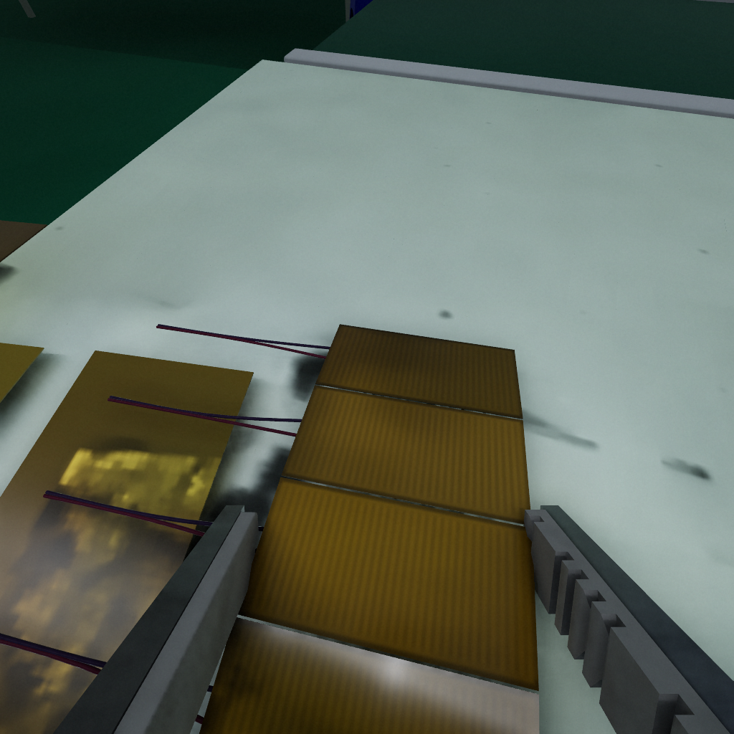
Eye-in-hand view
- pixel (504, 375) minus pixel (376, 665) depth (mm): 38
- lens-to-pixel (148, 152) distance (mm): 208
- pixel (727, 223) distance to camera (mm): 169
- pixel (552, 208) camera depth (mm): 176
- camera-to-pixel (226, 452) distance (mm): 109
- Euclidean pixel (226, 452)–pixel (376, 665) (mm): 69
- distance camera to pixel (677, 579) (mm): 90
